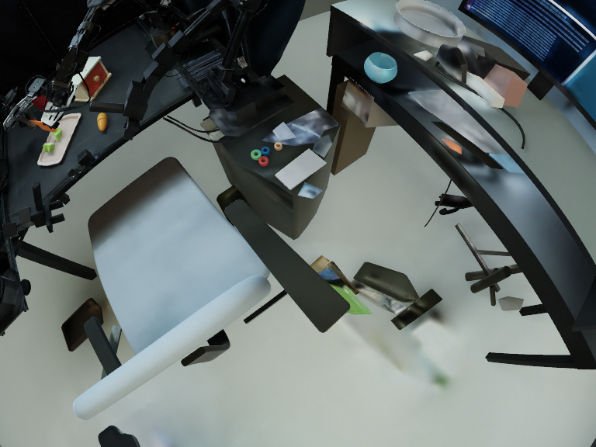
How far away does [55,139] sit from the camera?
78.2 centimetres

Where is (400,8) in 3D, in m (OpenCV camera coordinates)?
(0.290, -0.611, 0.639)

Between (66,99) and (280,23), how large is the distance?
623 mm

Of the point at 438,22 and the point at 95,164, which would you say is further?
the point at 95,164

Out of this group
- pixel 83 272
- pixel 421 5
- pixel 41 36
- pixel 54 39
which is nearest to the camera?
pixel 421 5

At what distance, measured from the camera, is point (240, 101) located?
2.343ft

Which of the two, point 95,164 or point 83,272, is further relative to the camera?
point 83,272

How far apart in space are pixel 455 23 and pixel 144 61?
1.103 metres

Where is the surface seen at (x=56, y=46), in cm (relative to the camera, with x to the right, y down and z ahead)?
(-111.4, -81.7, 84.2)

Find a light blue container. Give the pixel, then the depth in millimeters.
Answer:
(375, 62), 864 millimeters

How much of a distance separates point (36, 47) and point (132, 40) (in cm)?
49.2

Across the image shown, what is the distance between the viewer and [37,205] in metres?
0.502

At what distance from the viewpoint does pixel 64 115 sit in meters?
0.841

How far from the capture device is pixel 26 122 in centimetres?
67.0

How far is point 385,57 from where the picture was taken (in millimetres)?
839

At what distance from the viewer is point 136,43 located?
0.967 meters

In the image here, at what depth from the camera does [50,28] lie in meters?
0.750

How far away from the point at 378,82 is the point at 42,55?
147.3cm
